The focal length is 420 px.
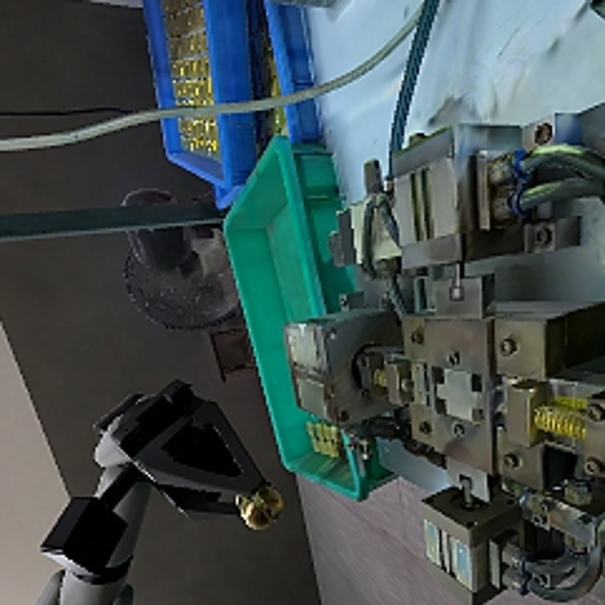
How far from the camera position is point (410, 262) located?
27.0cm

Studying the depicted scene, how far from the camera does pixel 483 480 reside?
250mm

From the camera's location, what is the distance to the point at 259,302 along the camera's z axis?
768 mm

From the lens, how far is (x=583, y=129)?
0.25 metres

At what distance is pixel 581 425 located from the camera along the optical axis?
0.18m

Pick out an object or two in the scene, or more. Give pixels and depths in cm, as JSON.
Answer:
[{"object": "pale cable", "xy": [139, 116], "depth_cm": 38.0}]

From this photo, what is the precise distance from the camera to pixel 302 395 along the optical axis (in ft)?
1.40

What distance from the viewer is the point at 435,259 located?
24.9 cm

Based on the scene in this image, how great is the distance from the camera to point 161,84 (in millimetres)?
907
